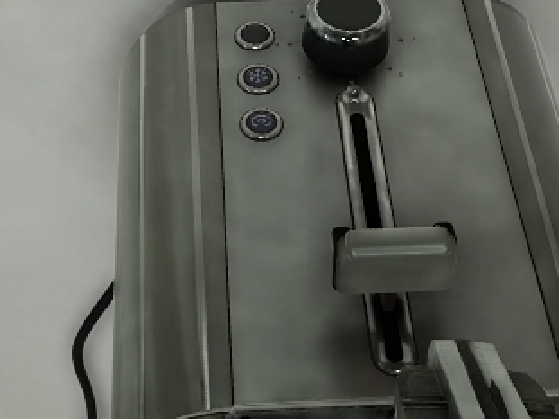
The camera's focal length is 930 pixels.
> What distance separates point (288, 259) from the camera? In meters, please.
0.243 m.
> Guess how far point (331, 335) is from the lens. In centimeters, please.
22.9 cm.
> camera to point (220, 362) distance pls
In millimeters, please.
224 mm.
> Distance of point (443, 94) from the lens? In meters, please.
0.280 m.
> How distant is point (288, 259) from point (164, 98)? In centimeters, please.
7.3 cm.
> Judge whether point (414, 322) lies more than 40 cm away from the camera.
No.
